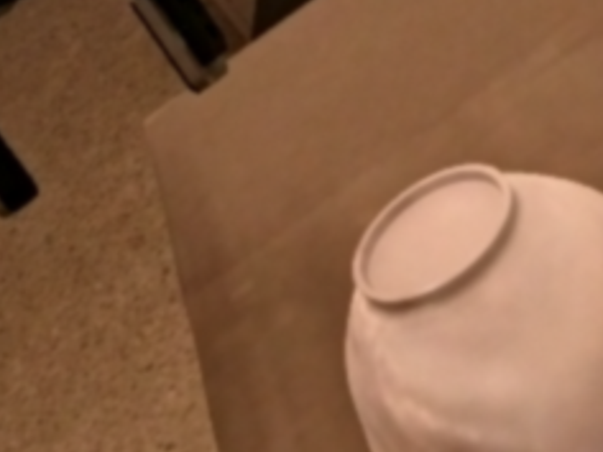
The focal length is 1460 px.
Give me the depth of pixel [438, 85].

68.4 cm

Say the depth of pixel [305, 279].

63.2 cm

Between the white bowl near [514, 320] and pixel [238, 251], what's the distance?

25.9 cm

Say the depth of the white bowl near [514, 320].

44.2 cm

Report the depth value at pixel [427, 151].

64.7 cm

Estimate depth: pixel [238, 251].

68.3 cm

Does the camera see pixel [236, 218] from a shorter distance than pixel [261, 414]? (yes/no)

no

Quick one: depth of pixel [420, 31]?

73.4 cm

